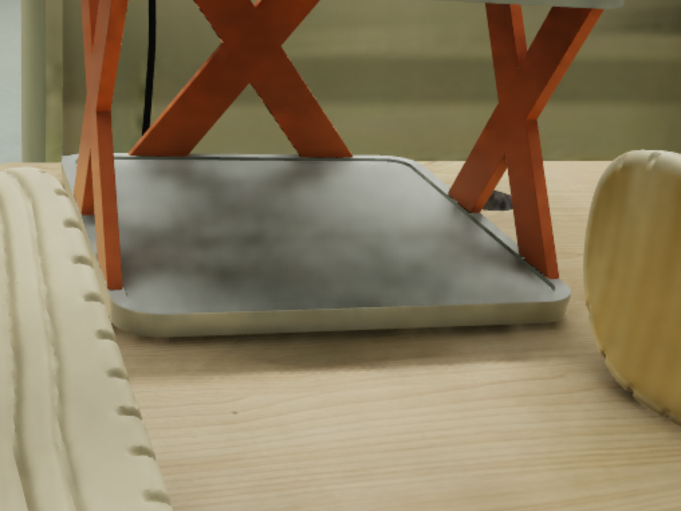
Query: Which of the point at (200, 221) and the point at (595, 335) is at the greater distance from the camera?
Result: The point at (200, 221)
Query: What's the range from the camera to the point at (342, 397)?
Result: 541 millimeters
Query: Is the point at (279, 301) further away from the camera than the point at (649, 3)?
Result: No
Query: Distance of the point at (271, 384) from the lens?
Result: 547 millimeters
